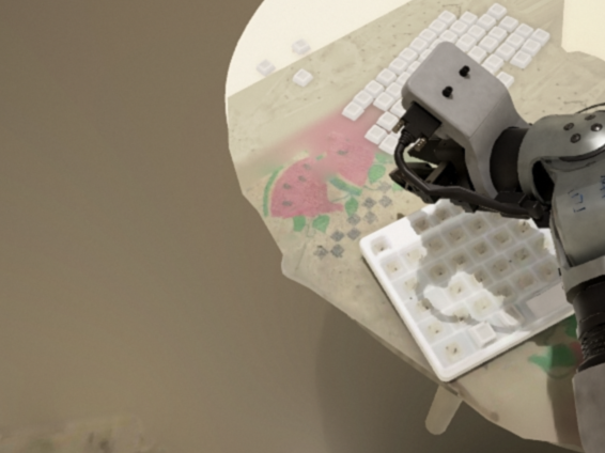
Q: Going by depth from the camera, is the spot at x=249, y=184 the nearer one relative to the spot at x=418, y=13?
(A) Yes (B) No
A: A
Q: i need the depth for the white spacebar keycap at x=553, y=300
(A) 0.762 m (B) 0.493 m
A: B
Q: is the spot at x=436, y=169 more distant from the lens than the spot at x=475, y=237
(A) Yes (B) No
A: B
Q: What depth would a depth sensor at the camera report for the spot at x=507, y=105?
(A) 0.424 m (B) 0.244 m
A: A
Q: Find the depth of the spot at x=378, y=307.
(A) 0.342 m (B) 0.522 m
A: B
